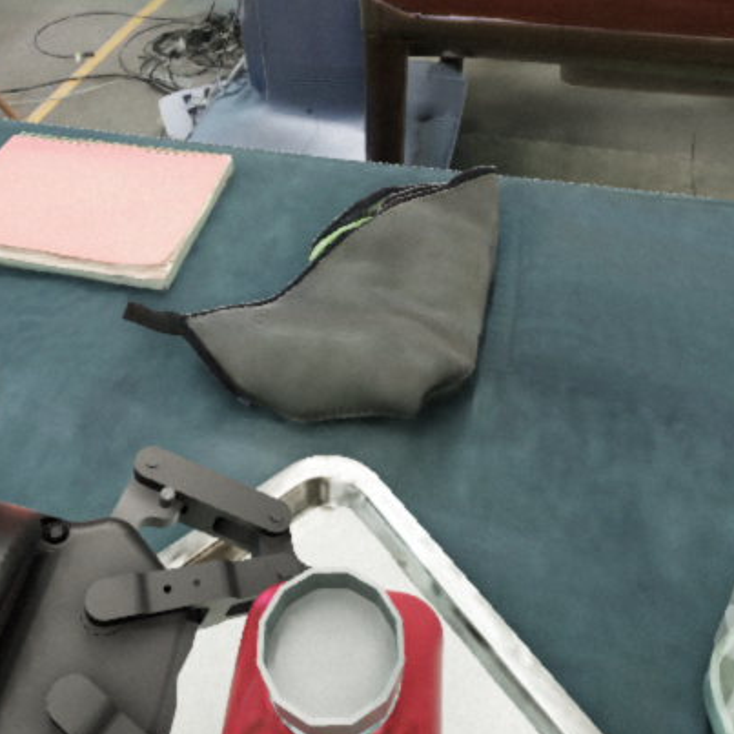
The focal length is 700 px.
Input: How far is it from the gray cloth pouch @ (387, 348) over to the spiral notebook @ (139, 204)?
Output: 260 millimetres
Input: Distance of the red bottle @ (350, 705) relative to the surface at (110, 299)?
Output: 387 millimetres
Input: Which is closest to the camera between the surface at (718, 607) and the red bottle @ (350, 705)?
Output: the red bottle @ (350, 705)
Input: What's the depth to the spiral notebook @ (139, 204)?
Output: 537 millimetres
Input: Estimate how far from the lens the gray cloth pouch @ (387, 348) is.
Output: 407 millimetres
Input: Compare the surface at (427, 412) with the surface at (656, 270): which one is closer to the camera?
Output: the surface at (427, 412)
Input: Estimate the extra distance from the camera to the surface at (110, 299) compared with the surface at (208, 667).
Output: 146 millimetres
